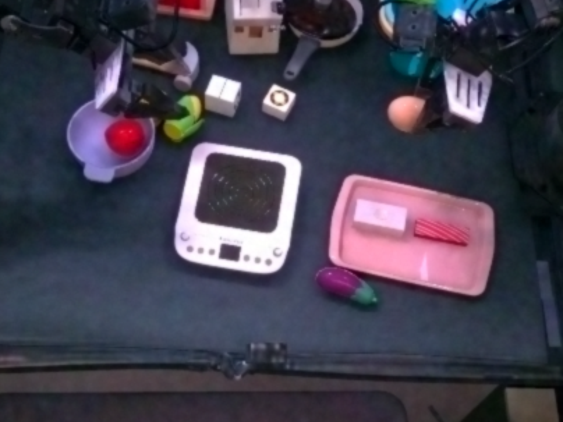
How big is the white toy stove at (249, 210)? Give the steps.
Physical span ≈ 15.5 cm
Edges: (181, 200), (293, 218)
Apparent span = √((293 − 181)² + (218 − 200)²) = 113 px
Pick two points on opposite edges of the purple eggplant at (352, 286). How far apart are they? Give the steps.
Physical span ≈ 7.8 cm
Edges: (318, 273), (373, 294)
Apparent span = √((373 − 318)² + (294 − 273)²) = 59 px
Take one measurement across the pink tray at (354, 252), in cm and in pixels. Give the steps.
Physical span ≈ 22.9 cm
Edges: (331, 216), (493, 252)
Apparent span = √((493 − 331)² + (252 − 216)²) = 166 px
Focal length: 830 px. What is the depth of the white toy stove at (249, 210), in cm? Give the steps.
Distance from the camera = focal length × physical span / apparent span = 830 × 15.5 / 113 = 113.8 cm
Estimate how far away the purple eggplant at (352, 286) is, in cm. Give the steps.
Distance from the camera = focal length × physical span / apparent span = 830 × 7.8 / 59 = 109.7 cm
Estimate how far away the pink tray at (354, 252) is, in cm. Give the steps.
Distance from the camera = focal length × physical span / apparent span = 830 × 22.9 / 166 = 114.5 cm
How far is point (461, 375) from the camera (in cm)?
108.5
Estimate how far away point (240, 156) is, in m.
1.154
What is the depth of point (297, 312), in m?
1.103
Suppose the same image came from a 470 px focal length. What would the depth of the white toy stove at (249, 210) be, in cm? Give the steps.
Distance from the camera = focal length × physical span / apparent span = 470 × 15.5 / 113 = 64.5 cm
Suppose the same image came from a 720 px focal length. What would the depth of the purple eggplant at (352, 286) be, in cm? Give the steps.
Distance from the camera = focal length × physical span / apparent span = 720 × 7.8 / 59 = 95.2 cm
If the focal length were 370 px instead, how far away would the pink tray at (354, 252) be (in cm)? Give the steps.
Distance from the camera = focal length × physical span / apparent span = 370 × 22.9 / 166 = 51.0 cm
